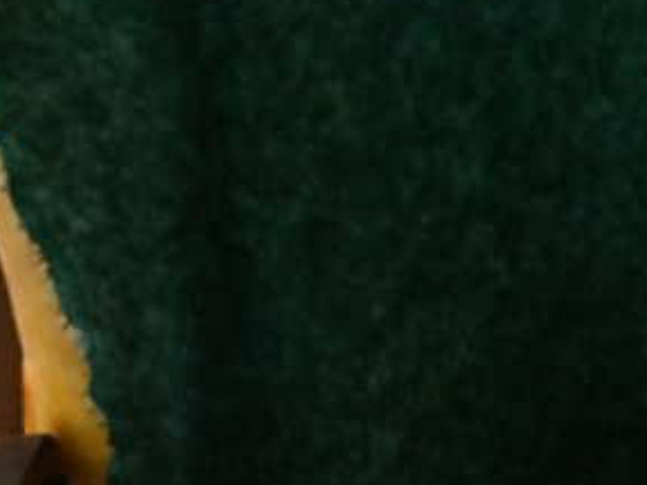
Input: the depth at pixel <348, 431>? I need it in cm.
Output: Pixel <348, 431> sits about 7.5cm away.
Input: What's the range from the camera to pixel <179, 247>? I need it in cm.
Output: 7.4cm, roughly.
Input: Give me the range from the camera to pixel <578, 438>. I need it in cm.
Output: 7.6cm from the camera.
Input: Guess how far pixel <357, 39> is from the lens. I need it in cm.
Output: Depth: 7.1cm.
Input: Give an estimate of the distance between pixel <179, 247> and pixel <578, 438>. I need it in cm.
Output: The distance is about 2.3cm.
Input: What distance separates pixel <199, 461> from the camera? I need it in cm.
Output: 7.7cm, roughly.
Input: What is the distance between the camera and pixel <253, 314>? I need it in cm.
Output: The depth is 7.5cm.
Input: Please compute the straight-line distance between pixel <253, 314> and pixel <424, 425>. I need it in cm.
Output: Roughly 1.1cm in a straight line.
